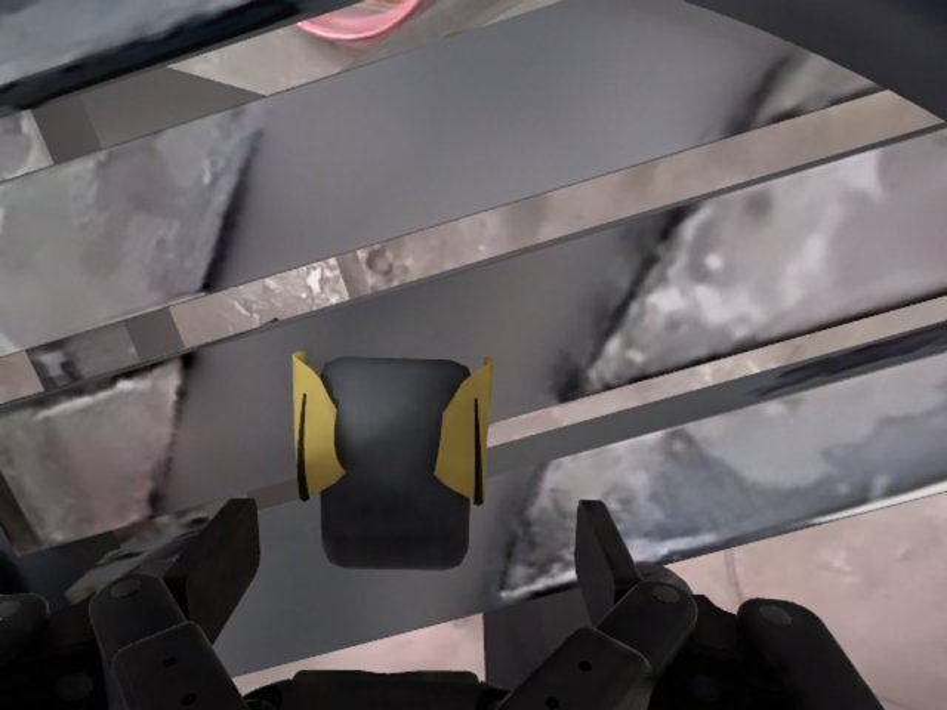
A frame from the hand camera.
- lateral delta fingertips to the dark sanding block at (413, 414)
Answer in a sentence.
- With respect to the gripper tips, the lateral displacement of the dark sanding block at (413, 414) is 3 millimetres left.
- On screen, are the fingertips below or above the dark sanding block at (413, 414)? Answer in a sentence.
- In the photo, the fingertips are below the dark sanding block at (413, 414).
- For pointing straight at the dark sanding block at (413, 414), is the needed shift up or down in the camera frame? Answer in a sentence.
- In image space, the end effector points at the dark sanding block at (413, 414) after moving up.
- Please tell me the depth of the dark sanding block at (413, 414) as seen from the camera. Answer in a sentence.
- The distance between the lens and the dark sanding block at (413, 414) is 176 millimetres.
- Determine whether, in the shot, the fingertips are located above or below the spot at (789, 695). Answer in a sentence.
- In the shot, the fingertips are above the spot at (789, 695).
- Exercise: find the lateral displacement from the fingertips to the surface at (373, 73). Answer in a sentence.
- The lateral offset of the surface at (373, 73) from the gripper fingertips is 14 millimetres left.
